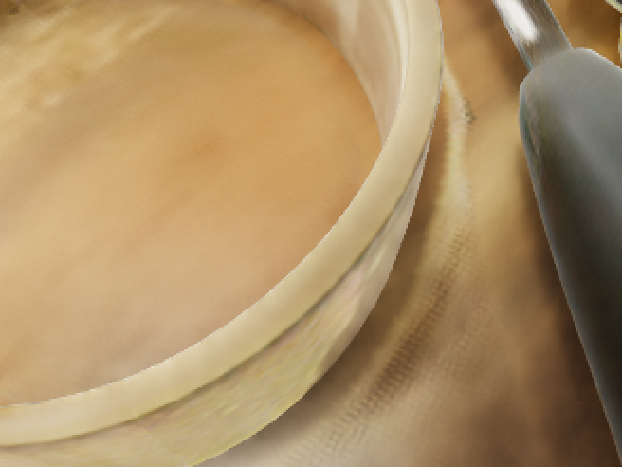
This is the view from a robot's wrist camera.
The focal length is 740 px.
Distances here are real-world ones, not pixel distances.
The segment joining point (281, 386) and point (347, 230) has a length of 0.019 m.
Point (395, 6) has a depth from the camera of 0.080 m.
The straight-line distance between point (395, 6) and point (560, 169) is 0.026 m.
